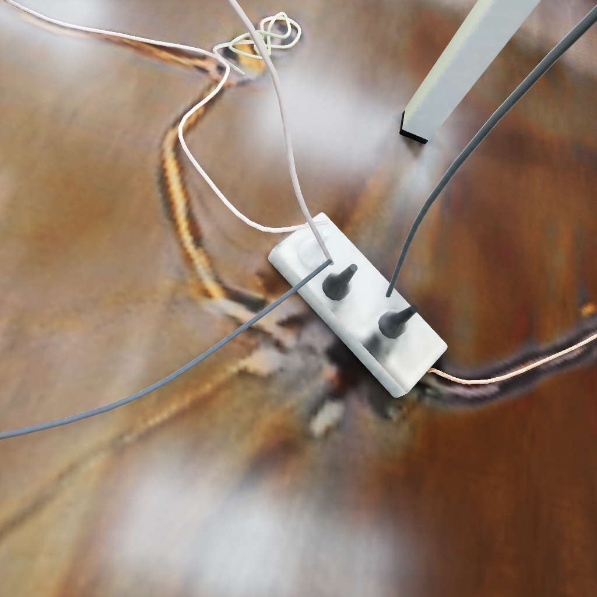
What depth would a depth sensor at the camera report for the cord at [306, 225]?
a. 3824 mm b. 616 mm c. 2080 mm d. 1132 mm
b. 616 mm
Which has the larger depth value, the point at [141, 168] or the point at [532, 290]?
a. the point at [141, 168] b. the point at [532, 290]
b. the point at [532, 290]
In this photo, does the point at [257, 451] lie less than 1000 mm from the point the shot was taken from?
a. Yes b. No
a. Yes
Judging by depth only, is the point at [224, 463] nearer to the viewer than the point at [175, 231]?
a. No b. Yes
b. Yes
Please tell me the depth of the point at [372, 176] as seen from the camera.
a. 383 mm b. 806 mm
b. 806 mm
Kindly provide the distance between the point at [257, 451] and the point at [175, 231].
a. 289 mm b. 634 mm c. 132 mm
a. 289 mm
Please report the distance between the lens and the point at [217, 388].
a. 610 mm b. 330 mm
a. 610 mm
